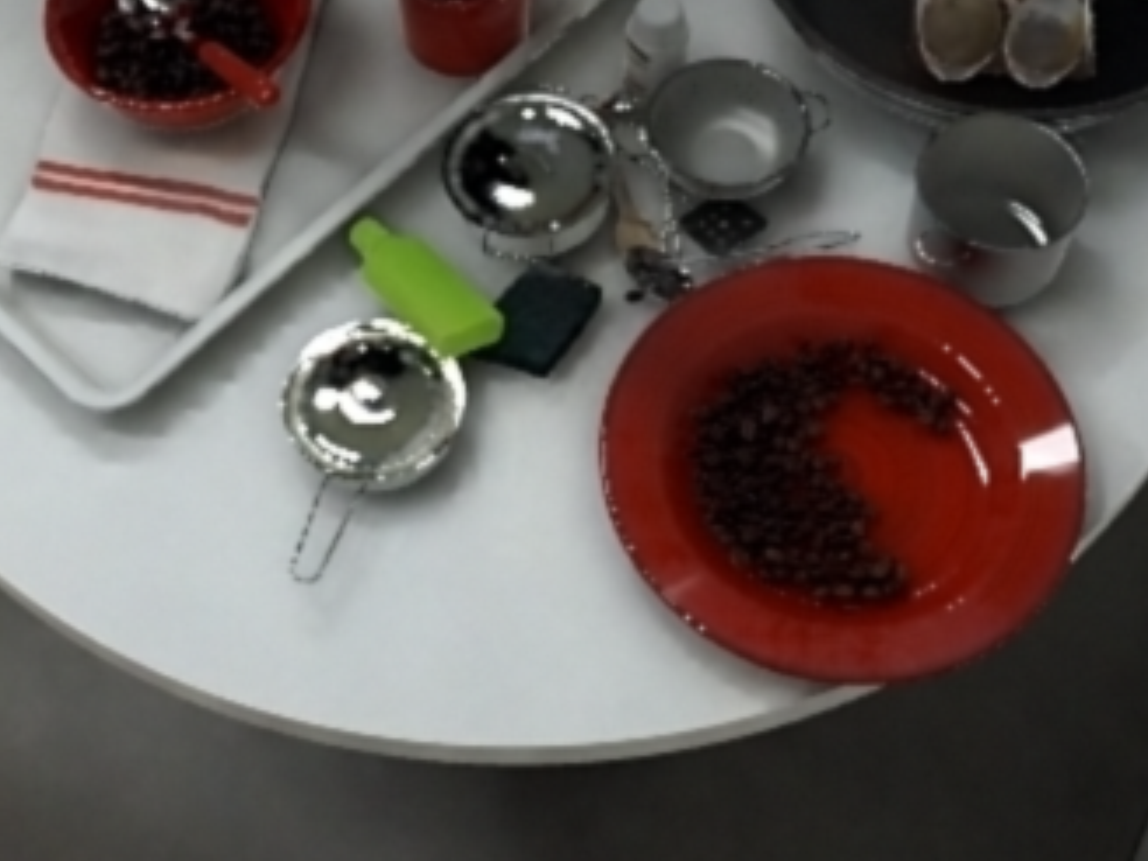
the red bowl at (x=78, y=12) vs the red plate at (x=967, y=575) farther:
red bowl
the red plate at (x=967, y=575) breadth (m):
0.26
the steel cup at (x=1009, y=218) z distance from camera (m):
1.20
